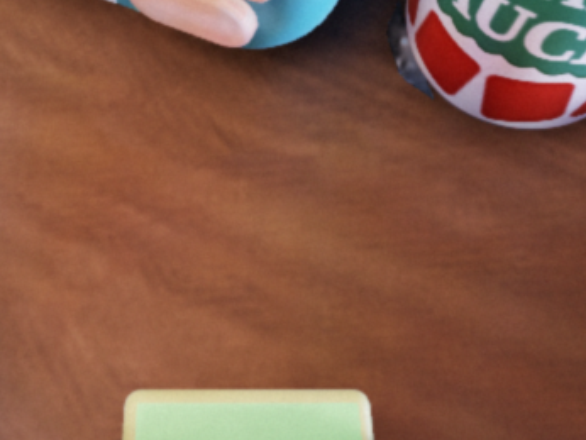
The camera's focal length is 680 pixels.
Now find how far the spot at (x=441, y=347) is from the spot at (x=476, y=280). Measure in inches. About 0.8 inches apart.
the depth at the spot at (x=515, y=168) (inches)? Roughly 7.7 inches from the viewpoint.
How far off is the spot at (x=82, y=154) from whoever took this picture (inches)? The camera is 7.4 inches from the spot at (x=82, y=154).
